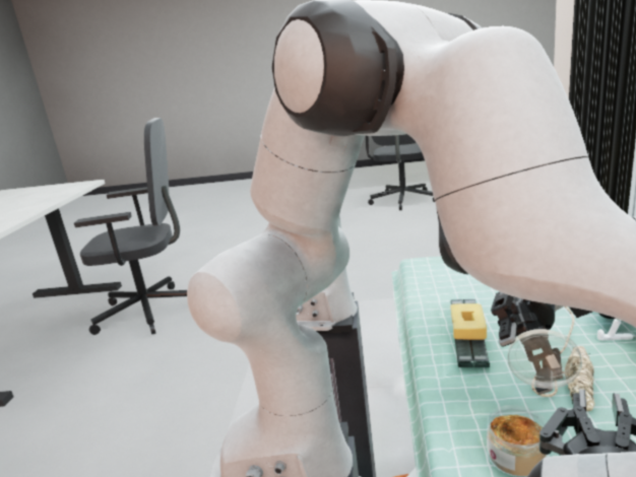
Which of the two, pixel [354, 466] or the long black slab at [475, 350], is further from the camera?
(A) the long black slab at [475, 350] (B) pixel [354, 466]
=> (A)
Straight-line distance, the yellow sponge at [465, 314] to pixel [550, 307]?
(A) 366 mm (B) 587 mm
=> (A)
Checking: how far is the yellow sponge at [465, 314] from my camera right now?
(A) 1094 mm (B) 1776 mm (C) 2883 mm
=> (A)
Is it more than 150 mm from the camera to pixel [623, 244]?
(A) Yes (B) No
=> (A)
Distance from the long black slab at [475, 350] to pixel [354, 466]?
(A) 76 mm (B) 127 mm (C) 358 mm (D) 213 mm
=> (C)
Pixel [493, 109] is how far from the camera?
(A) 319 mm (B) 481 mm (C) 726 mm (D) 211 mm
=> (A)
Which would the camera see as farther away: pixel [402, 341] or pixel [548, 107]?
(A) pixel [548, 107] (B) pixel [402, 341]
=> (B)
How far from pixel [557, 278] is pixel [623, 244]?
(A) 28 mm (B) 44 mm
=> (B)
